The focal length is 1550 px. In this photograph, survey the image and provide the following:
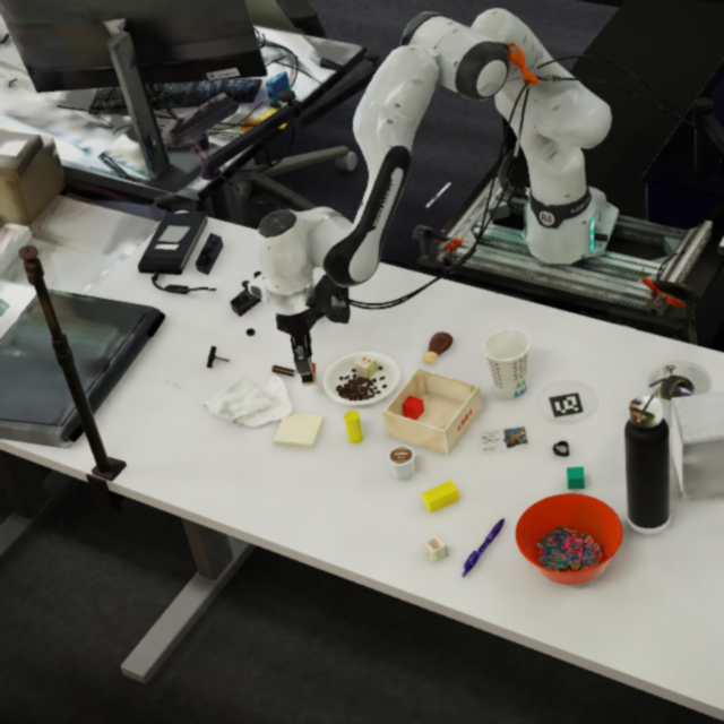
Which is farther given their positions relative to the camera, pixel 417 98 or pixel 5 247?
pixel 5 247

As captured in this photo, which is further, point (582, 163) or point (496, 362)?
point (582, 163)

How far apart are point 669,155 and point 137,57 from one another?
1.214 meters

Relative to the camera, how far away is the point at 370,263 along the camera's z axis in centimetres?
270.3

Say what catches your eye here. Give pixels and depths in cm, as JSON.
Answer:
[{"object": "orange-red bowl", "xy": [534, 524], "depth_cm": 262.7}, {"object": "wooden box", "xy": [441, 432], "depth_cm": 279.6}, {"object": "black bottle", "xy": [641, 499], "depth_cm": 257.1}, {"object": "pale yellow sticky notes", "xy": [287, 430], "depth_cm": 292.1}, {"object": "colored beads", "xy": [560, 549], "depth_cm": 261.9}]

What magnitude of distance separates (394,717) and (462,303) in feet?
3.018

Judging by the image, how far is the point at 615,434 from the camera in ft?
9.223

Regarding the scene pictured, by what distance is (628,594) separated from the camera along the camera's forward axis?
2.537 m

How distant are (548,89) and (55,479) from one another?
179.4 cm

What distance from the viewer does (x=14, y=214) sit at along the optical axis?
11.692ft

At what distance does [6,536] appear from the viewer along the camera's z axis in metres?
3.876

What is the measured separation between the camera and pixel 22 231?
350.3cm

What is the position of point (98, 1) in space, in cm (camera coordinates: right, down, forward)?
(-58.1, -79.6, 343.2)

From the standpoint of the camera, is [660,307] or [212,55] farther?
[212,55]

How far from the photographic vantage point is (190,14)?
3431 millimetres

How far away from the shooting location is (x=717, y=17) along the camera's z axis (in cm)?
390.3

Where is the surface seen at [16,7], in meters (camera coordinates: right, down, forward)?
(-0.773, -0.793, 3.476)

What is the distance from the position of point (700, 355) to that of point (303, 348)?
752 millimetres
